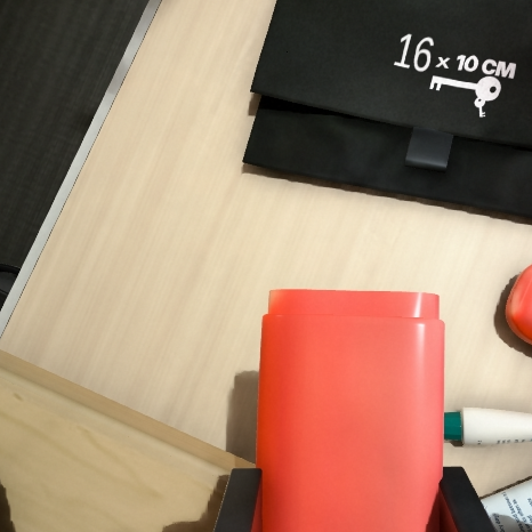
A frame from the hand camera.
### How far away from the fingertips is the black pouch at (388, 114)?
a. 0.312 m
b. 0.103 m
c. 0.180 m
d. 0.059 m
c

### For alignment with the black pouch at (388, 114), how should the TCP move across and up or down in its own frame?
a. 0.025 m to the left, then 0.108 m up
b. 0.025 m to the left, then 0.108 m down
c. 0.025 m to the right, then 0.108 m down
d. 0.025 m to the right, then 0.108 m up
d

